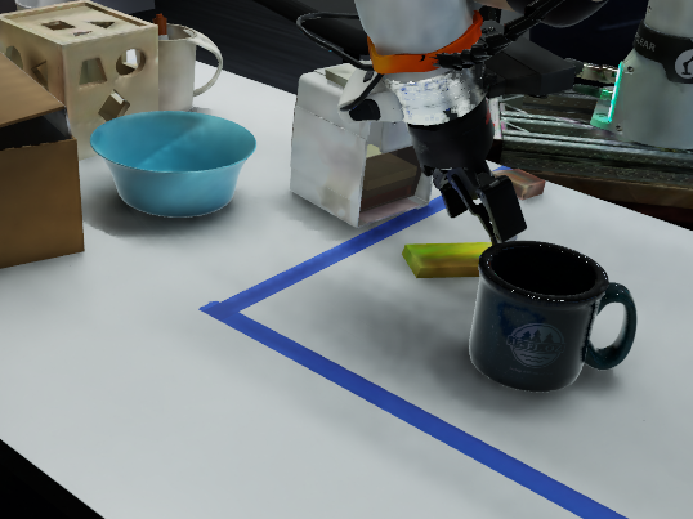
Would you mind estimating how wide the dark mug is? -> 13.2 centimeters
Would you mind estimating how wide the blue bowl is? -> 14.4 centimeters
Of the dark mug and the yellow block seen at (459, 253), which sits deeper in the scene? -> The yellow block
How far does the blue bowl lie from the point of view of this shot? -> 117.2 centimeters
